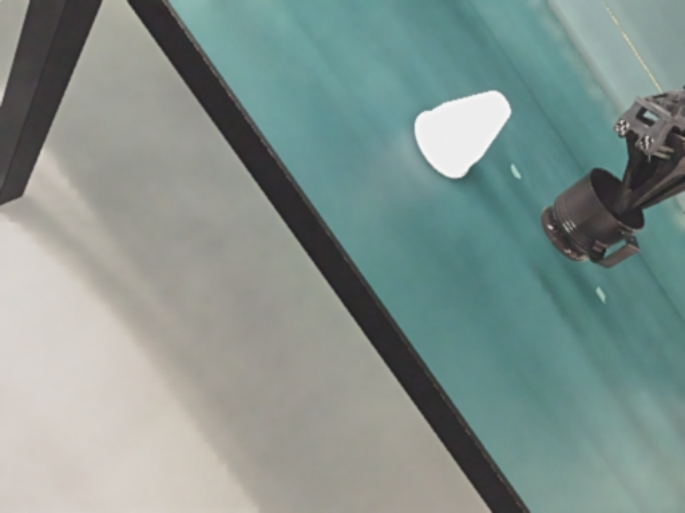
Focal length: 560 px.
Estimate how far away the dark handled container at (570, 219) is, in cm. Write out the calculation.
Real size: about 9.0 cm
Opposite edges: (567, 187), (623, 260)
Size in the image = sqrt((623 - 567)^2 + (260 - 187)^2) = 92 px
Distance = focal length * real size / size in the image = 560 * 9.0 / 92 = 54.8 cm
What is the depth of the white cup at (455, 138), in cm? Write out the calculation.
Real size: about 9.0 cm
Opposite edges: (422, 153), (509, 116)
Size in the image = sqrt((509 - 422)^2 + (153 - 116)^2) = 95 px
Distance = focal length * real size / size in the image = 560 * 9.0 / 95 = 53.1 cm
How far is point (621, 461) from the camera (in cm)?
59.1
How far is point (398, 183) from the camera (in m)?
0.537
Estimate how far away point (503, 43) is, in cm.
79.4
